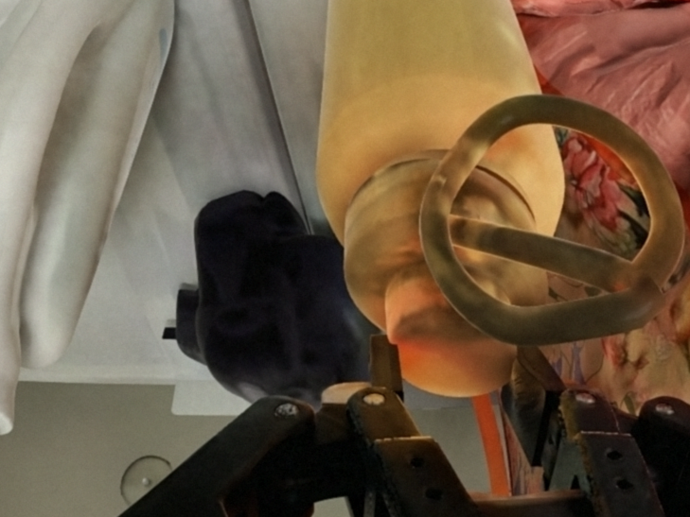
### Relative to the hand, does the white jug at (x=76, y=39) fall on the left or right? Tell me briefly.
That's left.

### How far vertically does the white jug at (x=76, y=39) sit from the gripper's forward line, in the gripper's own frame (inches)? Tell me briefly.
You need 4 inches up.

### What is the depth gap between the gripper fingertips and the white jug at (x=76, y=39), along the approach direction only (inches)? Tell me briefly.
Something like 4 inches.

